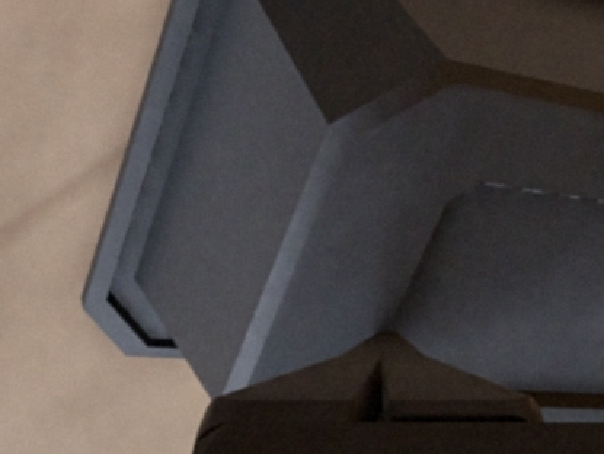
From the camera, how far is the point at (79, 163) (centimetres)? 23.9 centimetres
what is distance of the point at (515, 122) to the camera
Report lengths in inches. 7.6 inches
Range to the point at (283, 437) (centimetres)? 13.6 centimetres
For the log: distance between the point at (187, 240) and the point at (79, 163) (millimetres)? 29 millimetres
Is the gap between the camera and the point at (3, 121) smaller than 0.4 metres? yep
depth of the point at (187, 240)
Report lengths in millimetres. 232 millimetres
